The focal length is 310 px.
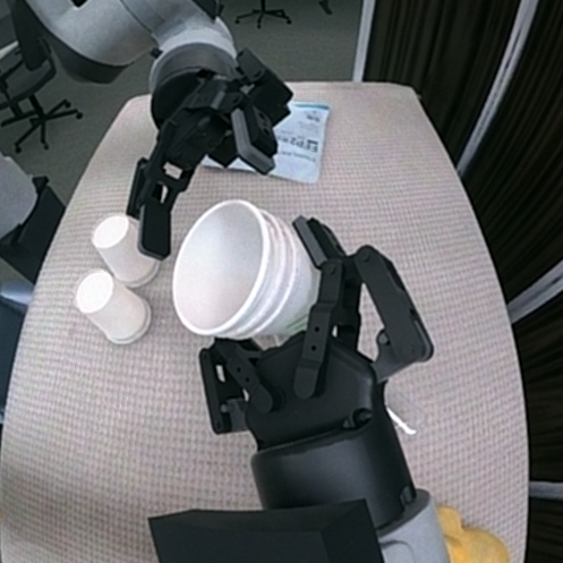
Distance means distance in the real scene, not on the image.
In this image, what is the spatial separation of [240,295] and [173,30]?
0.868ft

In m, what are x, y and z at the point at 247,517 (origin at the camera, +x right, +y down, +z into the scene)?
(-0.011, 0.084, 0.089)

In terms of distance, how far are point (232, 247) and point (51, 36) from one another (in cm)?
30.0

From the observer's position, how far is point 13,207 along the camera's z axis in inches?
16.18

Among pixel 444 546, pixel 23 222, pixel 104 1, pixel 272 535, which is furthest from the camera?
pixel 23 222

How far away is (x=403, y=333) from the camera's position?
0.404 ft

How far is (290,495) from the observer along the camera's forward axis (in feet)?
0.356

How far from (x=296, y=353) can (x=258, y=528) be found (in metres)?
0.093

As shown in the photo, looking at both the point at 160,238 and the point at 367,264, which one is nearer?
the point at 367,264

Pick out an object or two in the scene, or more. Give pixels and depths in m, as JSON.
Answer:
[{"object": "white cup", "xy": [221, 292], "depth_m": 0.199}]

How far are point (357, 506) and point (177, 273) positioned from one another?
0.151 meters

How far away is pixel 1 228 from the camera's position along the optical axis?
40.8cm

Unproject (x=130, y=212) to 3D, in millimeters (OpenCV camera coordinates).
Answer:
(-111, -49, 209)

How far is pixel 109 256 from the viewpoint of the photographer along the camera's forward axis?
333mm

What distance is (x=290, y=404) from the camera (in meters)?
0.151

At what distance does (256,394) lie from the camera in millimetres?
156

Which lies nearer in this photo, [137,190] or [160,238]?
[160,238]

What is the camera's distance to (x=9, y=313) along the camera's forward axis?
1.501ft
